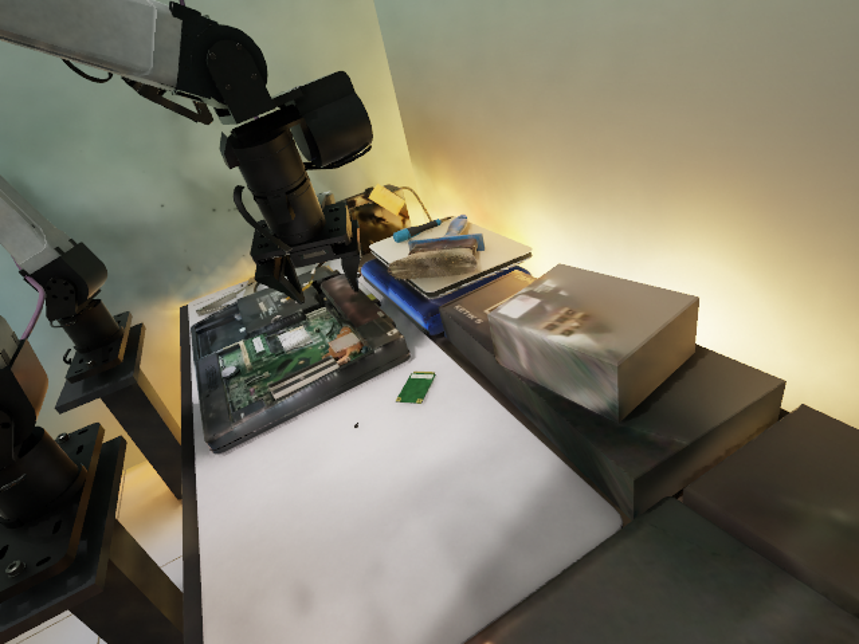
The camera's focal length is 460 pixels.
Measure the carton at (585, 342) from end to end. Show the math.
True size ≈ 15.9 cm
Edges: (488, 319), (680, 365)
Size in the image = sqrt((680 - 488)^2 + (365 - 319)^2) = 197 px
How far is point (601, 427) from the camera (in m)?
0.340
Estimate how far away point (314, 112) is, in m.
0.414
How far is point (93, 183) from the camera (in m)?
0.759
